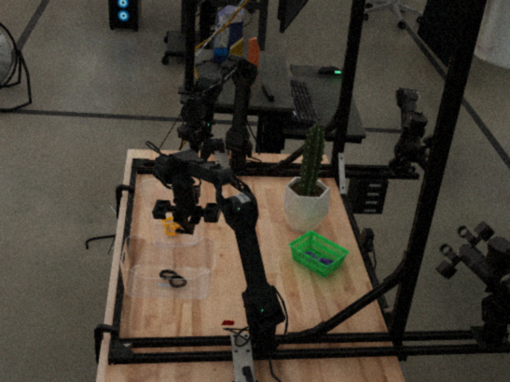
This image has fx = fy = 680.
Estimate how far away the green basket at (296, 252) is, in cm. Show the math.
Physical size ≈ 16.1 cm
Edge pixels: (294, 239), (339, 266)
Size in pixels = √((339 − 294)² + (266 − 239)²) = 52 px
Depth = focal length × physical size ÷ size in pixels = 680 × 16.1 ÷ 52 = 210.5 cm
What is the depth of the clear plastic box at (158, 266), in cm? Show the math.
Physical size ≈ 27.2 cm
Edge pixels: (120, 265), (214, 269)
Size in pixels = √((214 − 120)² + (269 − 265)²) = 94 px
Depth = focal length × physical size ÷ size in pixels = 680 × 27.2 ÷ 94 = 196.8 cm
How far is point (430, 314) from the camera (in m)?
3.292
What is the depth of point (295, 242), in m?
2.101
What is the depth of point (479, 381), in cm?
295.6
